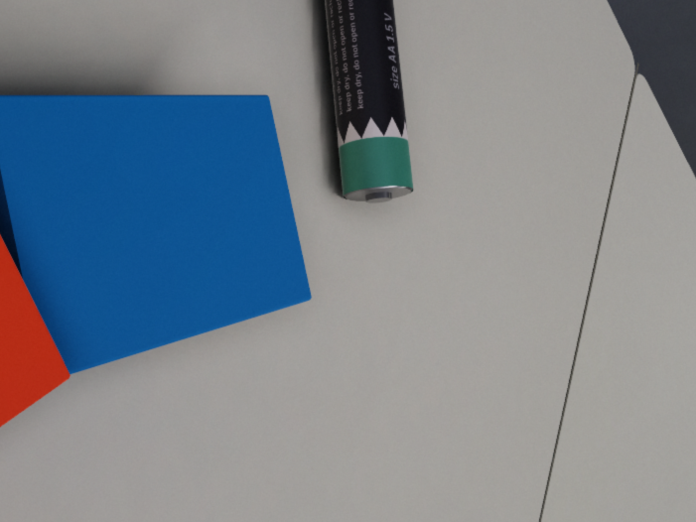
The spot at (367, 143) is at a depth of 17 centimeters.
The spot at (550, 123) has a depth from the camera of 26 centimeters.
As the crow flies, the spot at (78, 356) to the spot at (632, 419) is 22 centimeters.
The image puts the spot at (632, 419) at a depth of 28 centimeters.
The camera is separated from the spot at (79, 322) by 10 centimeters.
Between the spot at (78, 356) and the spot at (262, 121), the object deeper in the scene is the spot at (262, 121).
